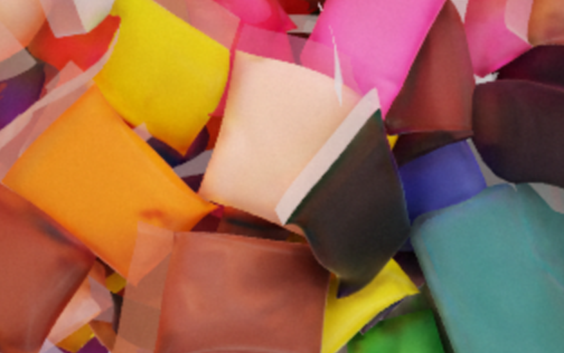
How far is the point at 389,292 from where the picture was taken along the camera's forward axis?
0.186 meters

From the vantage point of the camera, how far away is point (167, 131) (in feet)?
0.639

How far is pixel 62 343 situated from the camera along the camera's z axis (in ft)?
0.725

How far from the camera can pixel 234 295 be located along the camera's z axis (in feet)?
0.546

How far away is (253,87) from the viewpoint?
0.177m

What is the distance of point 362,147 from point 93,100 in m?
0.096

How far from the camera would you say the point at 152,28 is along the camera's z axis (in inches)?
6.78

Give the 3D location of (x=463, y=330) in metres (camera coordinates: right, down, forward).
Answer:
(0.069, 0.058, 0.163)

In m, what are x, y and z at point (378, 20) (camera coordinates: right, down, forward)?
(0.038, -0.055, 0.171)

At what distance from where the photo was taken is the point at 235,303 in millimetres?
165

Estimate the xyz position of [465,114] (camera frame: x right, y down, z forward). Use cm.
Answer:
(7.6, -2.4, 18.0)

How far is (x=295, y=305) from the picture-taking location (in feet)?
0.561

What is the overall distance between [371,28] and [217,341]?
0.397 feet

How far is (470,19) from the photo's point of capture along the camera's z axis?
0.182 meters

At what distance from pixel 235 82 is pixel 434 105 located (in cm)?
7.5
